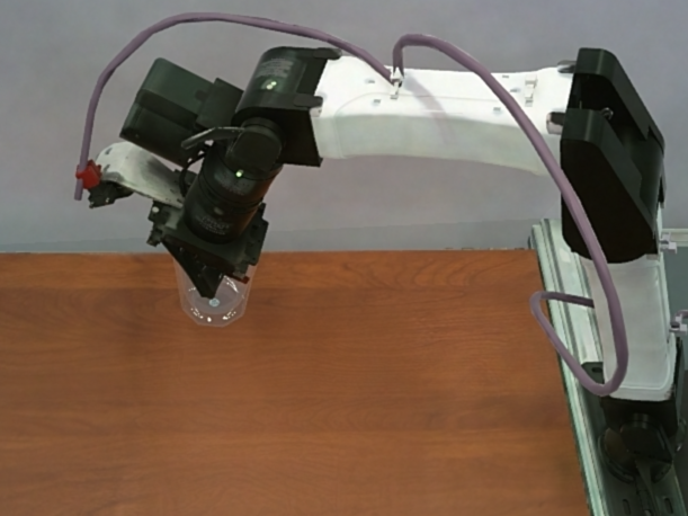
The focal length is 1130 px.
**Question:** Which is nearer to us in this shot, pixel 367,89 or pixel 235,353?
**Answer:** Pixel 367,89.

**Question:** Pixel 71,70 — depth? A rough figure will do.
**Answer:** Approximately 104 centimeters.

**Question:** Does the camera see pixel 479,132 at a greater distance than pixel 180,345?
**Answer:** No.

